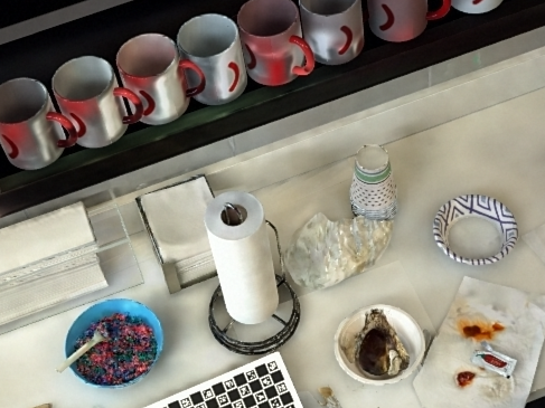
the stained white napkin located at (515, 331) z-depth: 2.09 m
range the plastic holder located at (85, 269) to the stained white napkin located at (515, 331): 0.77 m
the white bowl located at (347, 357) depth from viewpoint: 2.06 m
true distance the white bowl located at (347, 357) to the point at (329, 119): 0.47 m
distance from camera to the plastic holder located at (85, 269): 2.12 m
depth reading for the point at (329, 119): 2.25 m
depth of the point at (328, 338): 2.12 m
